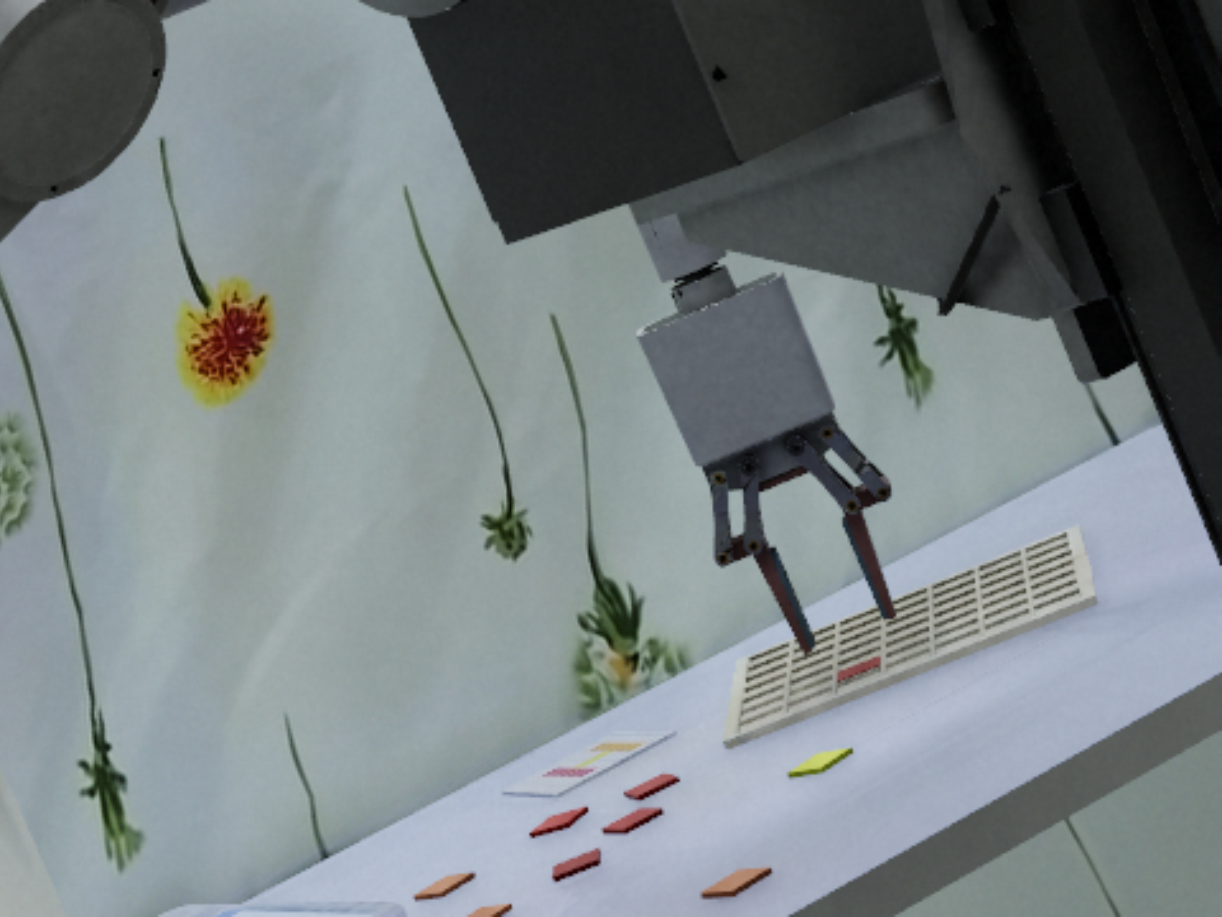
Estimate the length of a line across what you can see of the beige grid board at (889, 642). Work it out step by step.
Real span ≈ 22.0 cm
Edge pixels: (728, 706), (1089, 564)
Span in the image = sqrt((1089 - 728)^2 + (706 - 564)^2) = 388 px
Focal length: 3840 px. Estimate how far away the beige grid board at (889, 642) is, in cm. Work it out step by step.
Depth = focal length * real span / span in the image = 3840 * 22.0 / 388 = 217.7 cm
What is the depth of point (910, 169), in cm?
144.9
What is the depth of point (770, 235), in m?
1.530
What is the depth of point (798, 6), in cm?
143.7
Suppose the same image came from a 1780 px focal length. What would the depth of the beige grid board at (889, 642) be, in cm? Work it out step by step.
Depth = focal length * real span / span in the image = 1780 * 22.0 / 388 = 100.9 cm
